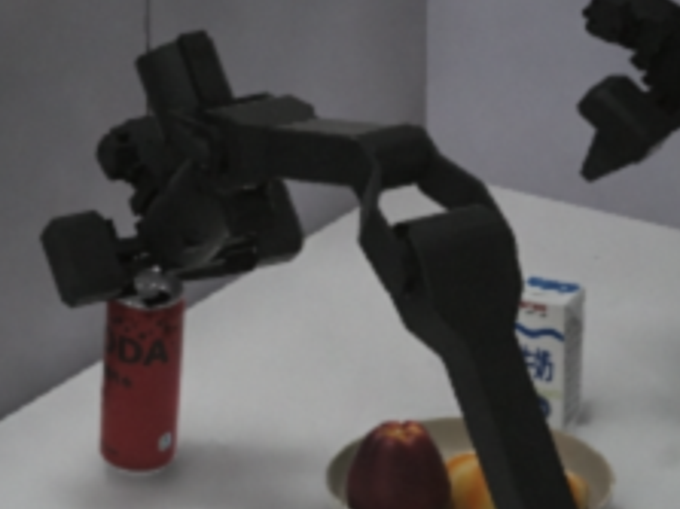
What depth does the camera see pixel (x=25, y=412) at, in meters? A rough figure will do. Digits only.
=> 3.5
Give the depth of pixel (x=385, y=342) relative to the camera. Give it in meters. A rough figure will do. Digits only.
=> 3.6
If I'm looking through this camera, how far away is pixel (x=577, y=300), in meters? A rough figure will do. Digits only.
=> 3.4
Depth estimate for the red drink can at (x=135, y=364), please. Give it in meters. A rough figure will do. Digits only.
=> 3.3
